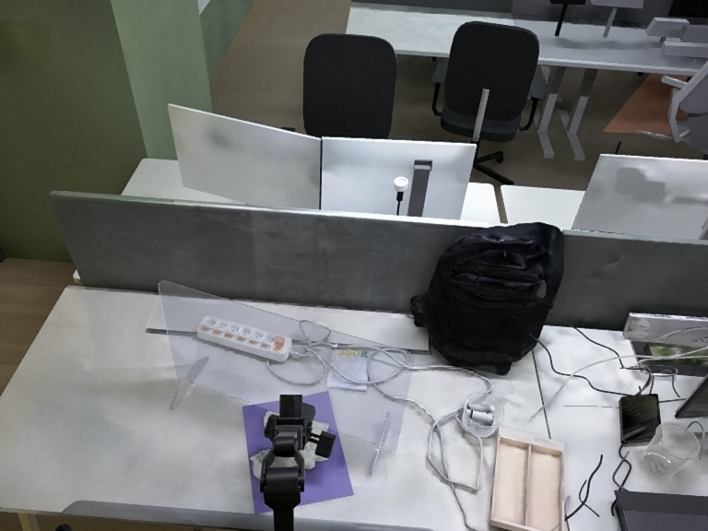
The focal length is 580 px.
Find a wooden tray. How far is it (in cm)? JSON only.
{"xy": [523, 496], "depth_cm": 153.7}
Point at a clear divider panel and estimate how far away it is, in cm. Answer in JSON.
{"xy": [273, 366], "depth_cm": 156.5}
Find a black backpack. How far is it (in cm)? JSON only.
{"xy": [484, 285], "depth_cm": 161.5}
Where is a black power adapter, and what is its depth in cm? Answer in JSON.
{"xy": [633, 417], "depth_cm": 170.5}
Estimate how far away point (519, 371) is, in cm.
184.0
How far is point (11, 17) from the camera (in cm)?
222.2
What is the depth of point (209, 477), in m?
1.541
